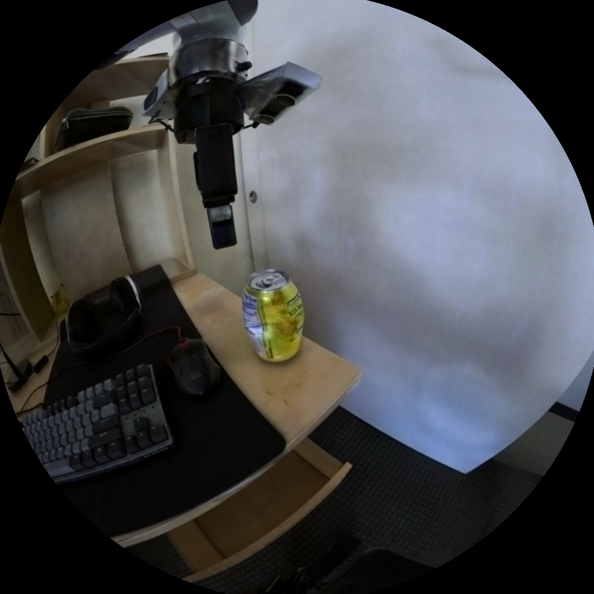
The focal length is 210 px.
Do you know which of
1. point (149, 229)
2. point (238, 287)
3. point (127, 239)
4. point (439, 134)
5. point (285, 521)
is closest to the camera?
point (285, 521)

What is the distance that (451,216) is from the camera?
349mm

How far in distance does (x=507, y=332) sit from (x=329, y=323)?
60.3 centimetres

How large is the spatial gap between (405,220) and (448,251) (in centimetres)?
12.6

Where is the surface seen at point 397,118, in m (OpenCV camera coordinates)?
(0.233, -0.415, 0.322)

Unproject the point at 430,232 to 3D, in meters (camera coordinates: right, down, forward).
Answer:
(0.308, -0.149, 0.403)

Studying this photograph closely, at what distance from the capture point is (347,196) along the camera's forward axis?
52.3cm

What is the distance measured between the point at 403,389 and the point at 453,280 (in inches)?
16.93

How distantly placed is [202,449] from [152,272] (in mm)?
659

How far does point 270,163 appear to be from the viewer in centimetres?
66.4

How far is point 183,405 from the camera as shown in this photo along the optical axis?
0.716ft

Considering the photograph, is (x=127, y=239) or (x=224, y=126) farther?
(x=127, y=239)

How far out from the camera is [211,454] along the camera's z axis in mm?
165

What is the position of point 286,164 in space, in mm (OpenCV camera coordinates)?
(-37, -454, 618)

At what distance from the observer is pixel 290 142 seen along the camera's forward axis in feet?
1.849

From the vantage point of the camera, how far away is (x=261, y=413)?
0.219 m

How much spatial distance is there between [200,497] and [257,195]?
100.2cm

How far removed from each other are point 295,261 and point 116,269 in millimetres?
704

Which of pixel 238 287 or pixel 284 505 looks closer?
pixel 284 505

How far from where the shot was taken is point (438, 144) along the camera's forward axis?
0.962 ft

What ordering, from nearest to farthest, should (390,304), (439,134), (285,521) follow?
(285,521) < (439,134) < (390,304)

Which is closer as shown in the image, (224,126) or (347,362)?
(224,126)

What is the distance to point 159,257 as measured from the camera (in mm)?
746
